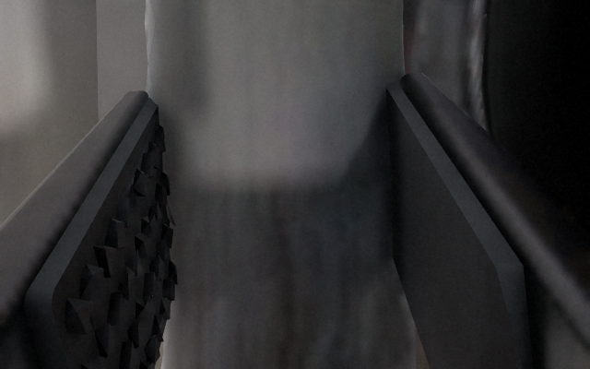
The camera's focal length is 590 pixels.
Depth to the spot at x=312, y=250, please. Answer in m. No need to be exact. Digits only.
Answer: 0.08
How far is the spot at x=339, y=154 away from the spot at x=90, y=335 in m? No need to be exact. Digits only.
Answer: 0.04
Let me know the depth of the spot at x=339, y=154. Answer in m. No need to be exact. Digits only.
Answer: 0.08
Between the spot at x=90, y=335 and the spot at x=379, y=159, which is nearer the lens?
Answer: spot at x=90, y=335
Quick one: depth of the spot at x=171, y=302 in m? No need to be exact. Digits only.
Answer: 0.08
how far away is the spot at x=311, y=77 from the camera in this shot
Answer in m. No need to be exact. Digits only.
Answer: 0.07
